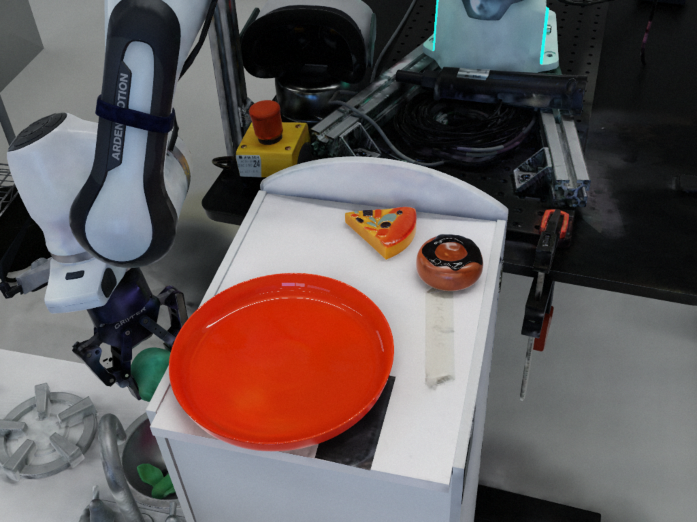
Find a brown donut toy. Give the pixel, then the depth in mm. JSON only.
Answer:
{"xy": [438, 263], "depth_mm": 734}

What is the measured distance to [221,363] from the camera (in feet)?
2.268

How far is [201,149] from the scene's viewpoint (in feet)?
7.676

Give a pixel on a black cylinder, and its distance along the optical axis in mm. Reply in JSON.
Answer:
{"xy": [513, 94], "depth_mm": 1046}

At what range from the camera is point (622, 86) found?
46.43 inches

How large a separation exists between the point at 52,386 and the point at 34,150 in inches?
18.15

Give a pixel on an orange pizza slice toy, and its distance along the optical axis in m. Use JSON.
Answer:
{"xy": [386, 237], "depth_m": 0.775}

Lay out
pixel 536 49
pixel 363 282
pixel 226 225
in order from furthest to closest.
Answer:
1. pixel 226 225
2. pixel 536 49
3. pixel 363 282

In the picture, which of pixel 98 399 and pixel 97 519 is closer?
pixel 97 519

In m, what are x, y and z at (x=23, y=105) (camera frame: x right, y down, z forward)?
(-0.999, -0.478, 2.549)

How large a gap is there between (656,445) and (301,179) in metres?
1.056

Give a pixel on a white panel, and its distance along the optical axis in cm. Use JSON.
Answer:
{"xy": [318, 178], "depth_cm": 83.3}

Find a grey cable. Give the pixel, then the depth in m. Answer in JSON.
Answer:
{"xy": [331, 101], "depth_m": 1.071}

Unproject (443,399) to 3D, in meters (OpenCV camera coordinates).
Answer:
(0.075, 0.110, 0.658)

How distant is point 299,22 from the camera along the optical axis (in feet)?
3.575

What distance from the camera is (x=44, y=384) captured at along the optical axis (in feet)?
3.727

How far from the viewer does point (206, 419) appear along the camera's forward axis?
650mm

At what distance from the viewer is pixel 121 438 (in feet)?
3.206

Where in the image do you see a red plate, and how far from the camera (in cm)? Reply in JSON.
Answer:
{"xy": [303, 344], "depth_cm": 70.1}

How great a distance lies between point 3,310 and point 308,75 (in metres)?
1.124

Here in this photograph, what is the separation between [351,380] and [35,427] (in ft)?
2.026

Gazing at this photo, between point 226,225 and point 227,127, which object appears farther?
point 226,225

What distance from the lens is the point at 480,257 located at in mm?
742
